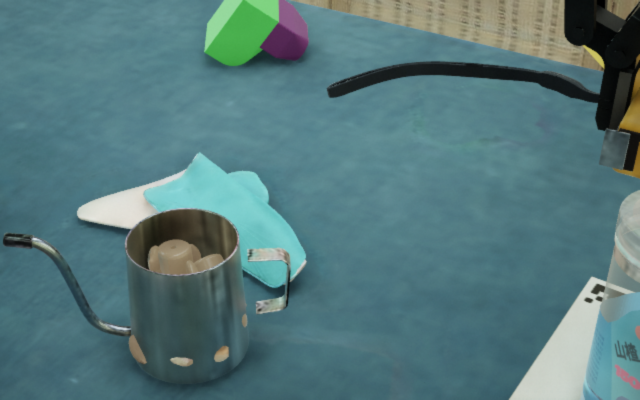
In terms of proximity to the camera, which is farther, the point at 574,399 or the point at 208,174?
the point at 208,174

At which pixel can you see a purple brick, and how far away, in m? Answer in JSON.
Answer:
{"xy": [282, 45], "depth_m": 0.909}

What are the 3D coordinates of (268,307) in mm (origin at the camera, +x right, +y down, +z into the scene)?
(-30, 63, 596)

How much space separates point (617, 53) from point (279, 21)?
52.3cm

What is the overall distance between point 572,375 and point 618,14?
0.957 m

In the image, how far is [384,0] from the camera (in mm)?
1635

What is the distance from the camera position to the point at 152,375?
58.5cm

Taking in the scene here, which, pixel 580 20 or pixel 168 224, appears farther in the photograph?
pixel 168 224

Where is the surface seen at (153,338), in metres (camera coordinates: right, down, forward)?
(-0.094, 0.078, 0.569)

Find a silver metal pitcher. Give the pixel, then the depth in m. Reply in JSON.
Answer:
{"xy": [198, 313], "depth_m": 0.557}

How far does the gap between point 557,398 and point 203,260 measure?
215 mm

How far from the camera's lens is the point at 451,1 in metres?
1.544

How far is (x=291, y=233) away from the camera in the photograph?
2.202 feet

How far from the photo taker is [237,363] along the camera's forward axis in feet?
1.946

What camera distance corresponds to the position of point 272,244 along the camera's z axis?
66.8 cm

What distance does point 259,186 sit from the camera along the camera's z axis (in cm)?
73.0

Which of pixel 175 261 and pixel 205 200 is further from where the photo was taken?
pixel 205 200

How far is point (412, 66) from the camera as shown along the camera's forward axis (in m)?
0.507

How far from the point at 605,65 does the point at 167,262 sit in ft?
0.925
